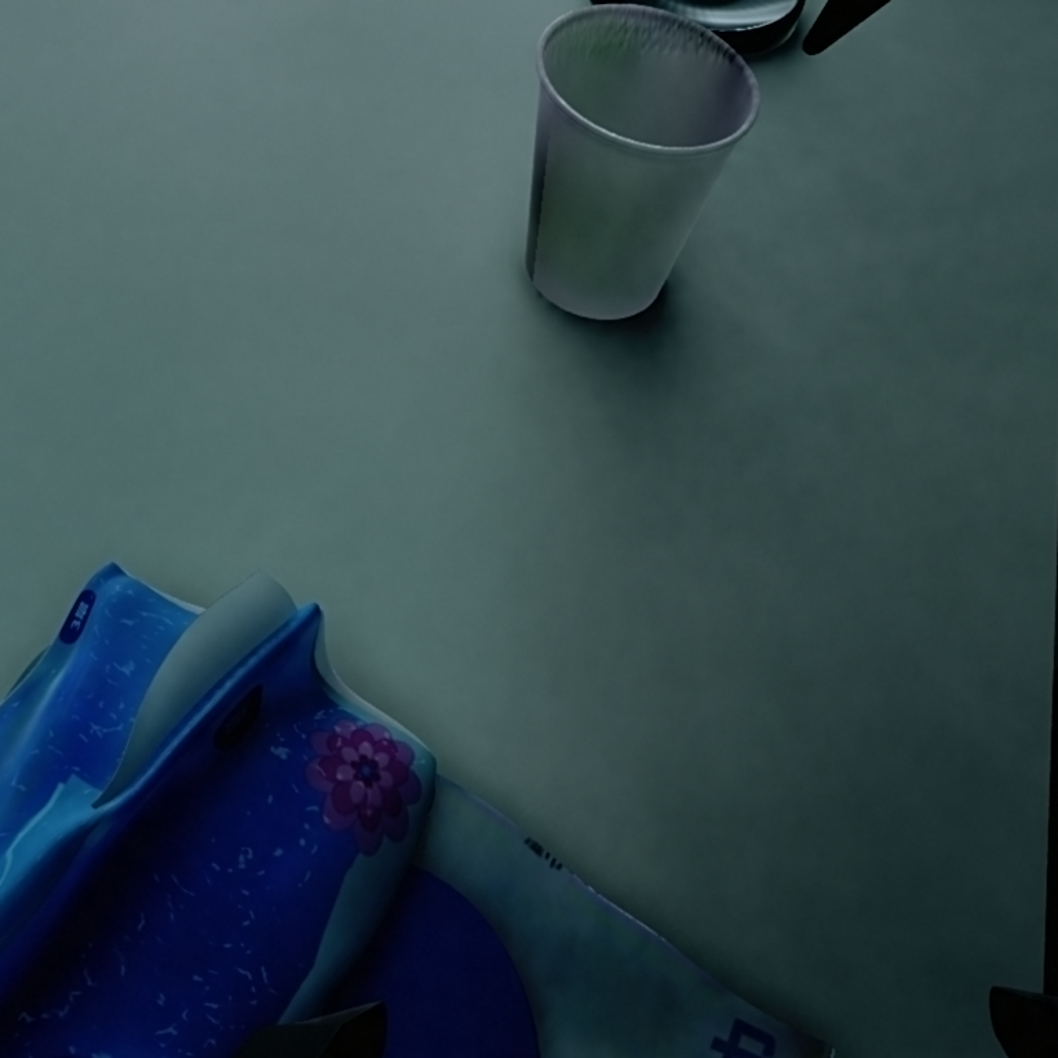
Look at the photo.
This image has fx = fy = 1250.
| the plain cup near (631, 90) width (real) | 0.063 meters. |
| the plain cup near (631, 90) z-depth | 0.440 meters. |
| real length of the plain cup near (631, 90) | 0.103 meters. |
